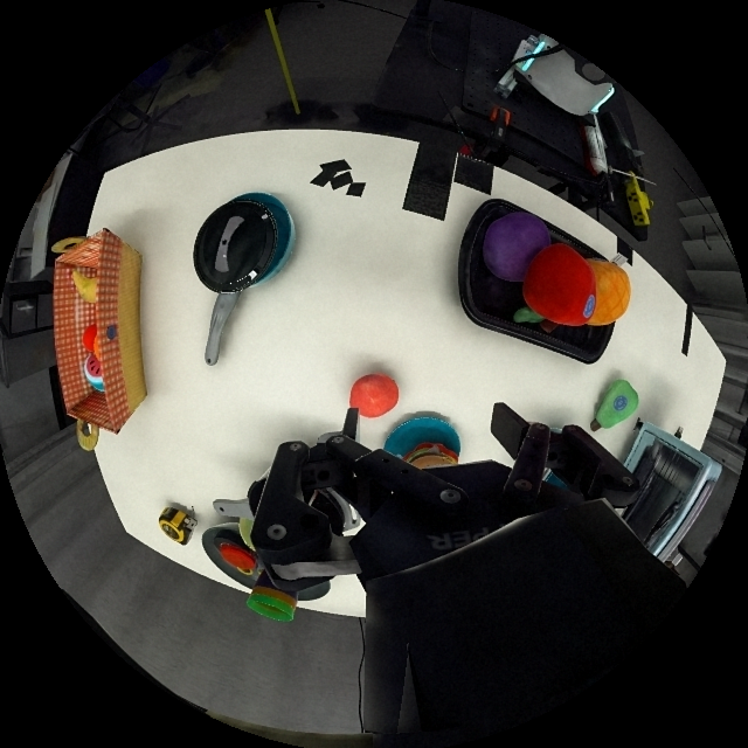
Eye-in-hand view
Along the gripper's pointing direction, how far is the fingertip plane from the red plush fruit at (553, 270)? Answer in m.
Answer:
0.034 m
how do i move the hand so it points straight at the red plush fruit at (553, 270), left/right and up/down
Answer in m.
Answer:
right: 0.122 m and up: 0.108 m
How far do the arm's fingertips sit from the surface at (231, 343)? Answer in m.
Answer:
0.251 m
I need to point straight at the lid at (217, 255). How much left/right, how much up/down? Answer in m.
Answer:
left: 0.198 m and up: 0.131 m
how far forward must the claw go to be level with the green plush pear at (615, 400)
Answer in m.
Answer:
0.089 m
